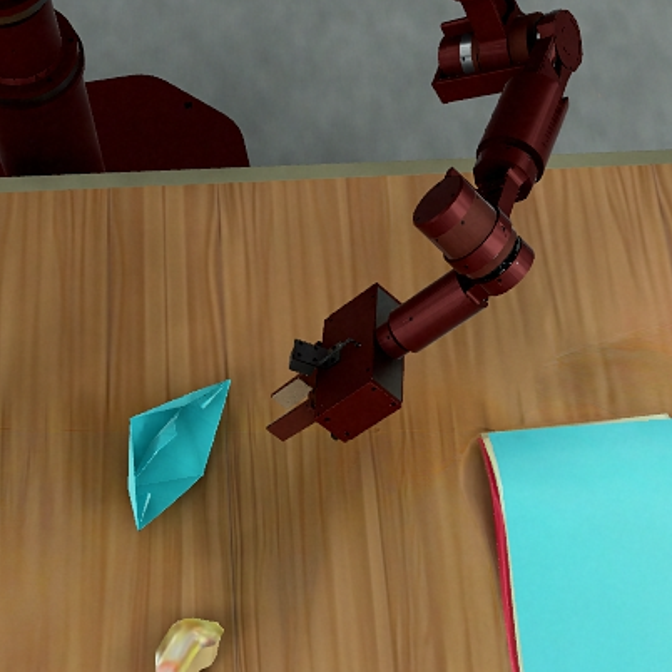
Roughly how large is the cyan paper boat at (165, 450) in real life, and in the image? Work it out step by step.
Actual size ≈ 14.7 cm
Opposite edges: (142, 528), (182, 396)
Size in pixels = √((182 − 142)² + (528 − 396)²) = 138 px
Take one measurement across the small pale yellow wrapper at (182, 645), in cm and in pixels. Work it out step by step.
Actual size ≈ 5.8 cm
Opposite edges: (159, 645), (218, 645)
Size in pixels = 218 − 159 = 59 px
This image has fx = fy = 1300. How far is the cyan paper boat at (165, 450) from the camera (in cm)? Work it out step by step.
Distance from the camera = focal length × actual size / size in pixels = 1300 × 14.7 / 138 = 138.5 cm
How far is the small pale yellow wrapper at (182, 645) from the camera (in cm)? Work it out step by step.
Distance from the camera = focal length × actual size / size in pixels = 1300 × 5.8 / 59 = 127.8 cm
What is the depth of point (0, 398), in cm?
140.9
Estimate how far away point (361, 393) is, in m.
1.179
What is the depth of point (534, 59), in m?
1.279
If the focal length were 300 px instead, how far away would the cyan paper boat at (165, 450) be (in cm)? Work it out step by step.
Distance from the camera = focal length × actual size / size in pixels = 300 × 14.7 / 138 = 32.0 cm
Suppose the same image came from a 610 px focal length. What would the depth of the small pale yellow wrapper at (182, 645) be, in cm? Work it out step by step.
Distance from the camera = focal length × actual size / size in pixels = 610 × 5.8 / 59 = 60.0 cm
